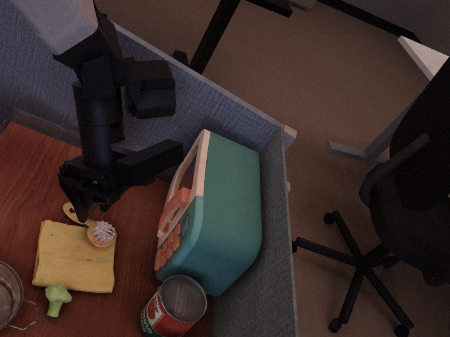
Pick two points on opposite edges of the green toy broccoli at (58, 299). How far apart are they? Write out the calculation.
True size ≈ 3.3 cm
Edges: (57, 284), (59, 310)
Size in pixels = √((59 − 57)² + (310 − 284)²) = 26 px
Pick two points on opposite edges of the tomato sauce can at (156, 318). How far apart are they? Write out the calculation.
True size ≈ 6.5 cm
Edges: (143, 309), (182, 336)
Size in pixels = √((182 − 143)² + (336 − 309)²) = 47 px
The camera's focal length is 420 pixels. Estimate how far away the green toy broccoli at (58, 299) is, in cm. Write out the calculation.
Distance = focal length × true size / size in pixels = 420 × 3.3 / 26 = 53.3 cm
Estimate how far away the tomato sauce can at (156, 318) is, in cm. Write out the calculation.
Distance = focal length × true size / size in pixels = 420 × 6.5 / 47 = 58.1 cm
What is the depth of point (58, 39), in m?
0.412
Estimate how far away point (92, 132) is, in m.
0.515
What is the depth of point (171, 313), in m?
0.527
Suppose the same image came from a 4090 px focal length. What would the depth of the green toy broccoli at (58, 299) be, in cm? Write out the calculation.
Distance = focal length × true size / size in pixels = 4090 × 3.3 / 26 = 519.1 cm
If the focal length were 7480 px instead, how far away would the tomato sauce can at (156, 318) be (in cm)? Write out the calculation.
Distance = focal length × true size / size in pixels = 7480 × 6.5 / 47 = 1034.5 cm
